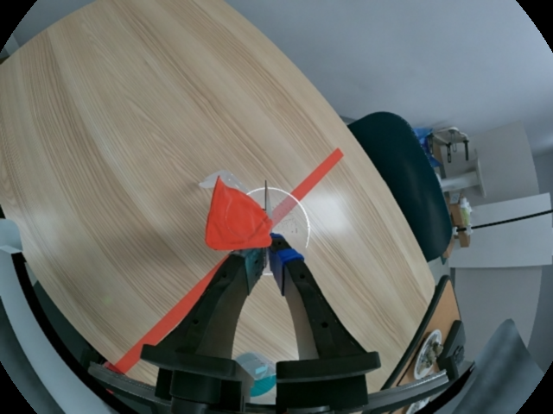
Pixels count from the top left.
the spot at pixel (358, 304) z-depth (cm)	38
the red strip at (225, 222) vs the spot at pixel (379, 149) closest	red strip at (225, 222)
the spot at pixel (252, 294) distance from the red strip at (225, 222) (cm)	27
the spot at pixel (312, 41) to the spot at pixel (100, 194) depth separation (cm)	48
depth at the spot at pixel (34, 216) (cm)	17
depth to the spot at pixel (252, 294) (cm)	30
